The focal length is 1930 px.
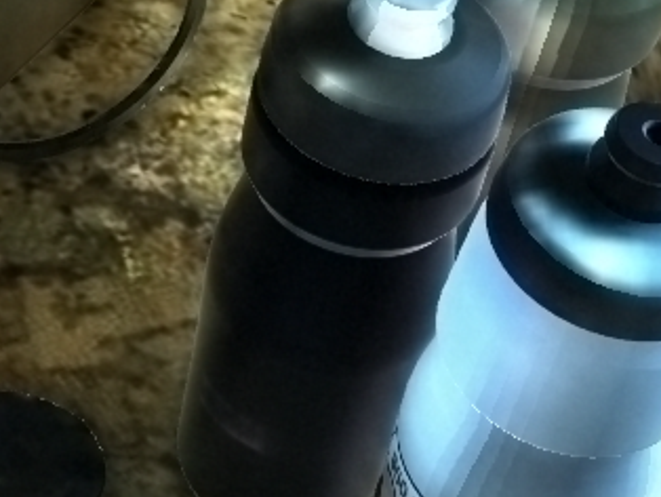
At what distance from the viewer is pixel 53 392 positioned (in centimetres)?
67.6

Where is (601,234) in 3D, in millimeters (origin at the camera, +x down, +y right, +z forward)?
(-3, 65, 465)

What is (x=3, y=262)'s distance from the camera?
2.328ft

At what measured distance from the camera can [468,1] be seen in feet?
1.747

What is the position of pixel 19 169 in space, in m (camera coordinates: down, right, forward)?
(-0.030, -0.118, 0.741)

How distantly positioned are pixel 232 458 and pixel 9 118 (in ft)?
0.678

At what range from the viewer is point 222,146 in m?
0.768

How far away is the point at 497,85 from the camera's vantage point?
0.515 metres

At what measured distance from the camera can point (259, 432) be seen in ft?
1.965

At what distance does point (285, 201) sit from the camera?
0.530 meters

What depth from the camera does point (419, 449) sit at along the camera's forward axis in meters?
0.536
